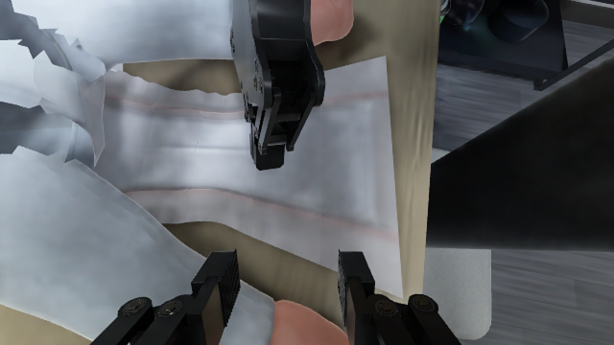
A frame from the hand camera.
**Question:** The surface at (605, 90): nearer than 8 cm to the end effector's fingertips? Reply YES or NO.
**Answer:** NO

**Question:** The surface at (349, 169): nearer than 6.6 cm to the end effector's fingertips? Reply YES or NO.
**Answer:** NO

**Question:** The surface at (67, 337): nearer than 7.6 cm to the end effector's fingertips? Reply YES or NO.
**Answer:** NO

